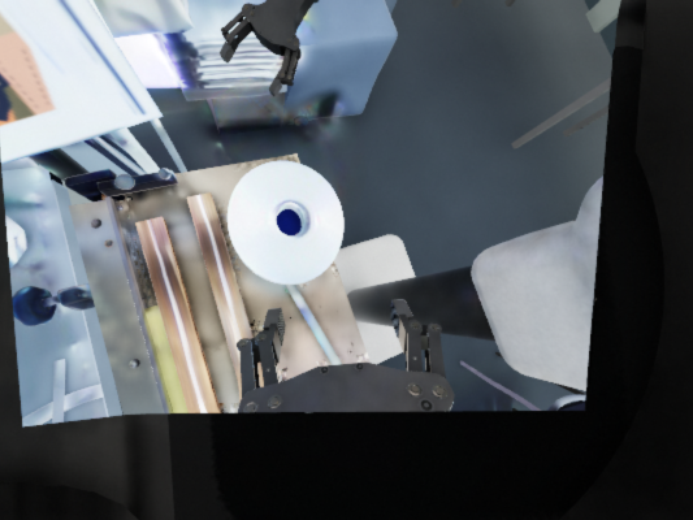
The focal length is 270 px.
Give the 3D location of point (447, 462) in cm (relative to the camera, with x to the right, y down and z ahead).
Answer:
(0.6, 1.3, 1.8)

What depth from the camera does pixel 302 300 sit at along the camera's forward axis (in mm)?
381

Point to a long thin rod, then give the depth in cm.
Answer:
[308,312], 38.0 cm

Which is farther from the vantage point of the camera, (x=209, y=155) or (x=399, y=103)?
(x=399, y=103)

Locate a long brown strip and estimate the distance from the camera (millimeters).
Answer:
(199,395), 321 millimeters

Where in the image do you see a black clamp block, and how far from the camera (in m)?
[155,178], 0.341 m

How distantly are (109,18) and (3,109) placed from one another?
0.564 m

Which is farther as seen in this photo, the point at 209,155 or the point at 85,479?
the point at 209,155

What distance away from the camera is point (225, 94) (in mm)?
1001

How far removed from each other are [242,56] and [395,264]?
957 mm

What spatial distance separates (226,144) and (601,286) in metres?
1.489

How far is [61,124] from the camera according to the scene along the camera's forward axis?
23.1 centimetres

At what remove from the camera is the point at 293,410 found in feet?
0.354

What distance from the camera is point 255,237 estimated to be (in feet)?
1.003

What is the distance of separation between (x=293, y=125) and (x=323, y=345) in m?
1.326

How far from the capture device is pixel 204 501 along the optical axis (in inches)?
0.68

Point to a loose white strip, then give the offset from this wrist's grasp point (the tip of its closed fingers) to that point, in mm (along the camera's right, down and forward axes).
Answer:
[57, 406], offset (-506, 225, 263)

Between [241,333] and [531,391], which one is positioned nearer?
[241,333]

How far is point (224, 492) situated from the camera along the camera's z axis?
0.017 m

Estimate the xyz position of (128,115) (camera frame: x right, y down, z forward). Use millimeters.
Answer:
(-221, -147, 254)

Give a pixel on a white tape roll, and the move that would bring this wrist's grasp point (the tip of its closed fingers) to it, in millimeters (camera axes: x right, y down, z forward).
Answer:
(286, 193), offset (-69, -117, 147)

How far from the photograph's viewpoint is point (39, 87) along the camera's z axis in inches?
7.98
